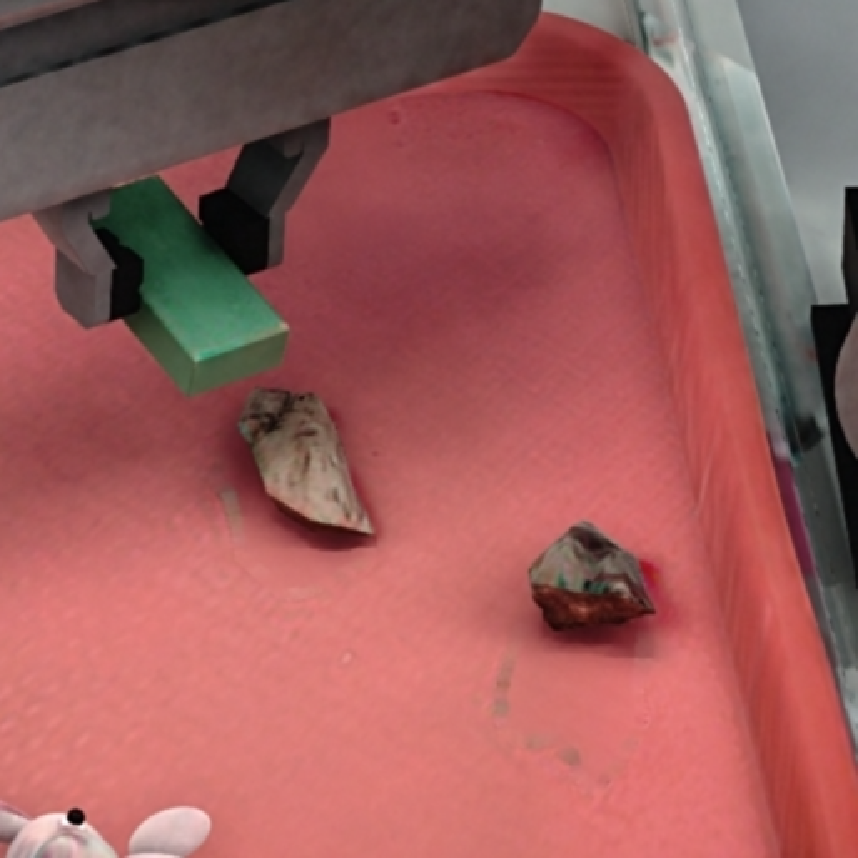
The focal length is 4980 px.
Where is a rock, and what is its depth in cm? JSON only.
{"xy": [576, 595], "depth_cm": 120.3}
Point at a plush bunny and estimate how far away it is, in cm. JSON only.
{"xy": [65, 828], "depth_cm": 112.8}
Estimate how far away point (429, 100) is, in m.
1.39
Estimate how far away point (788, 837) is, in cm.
115.6
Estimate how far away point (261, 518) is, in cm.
125.7
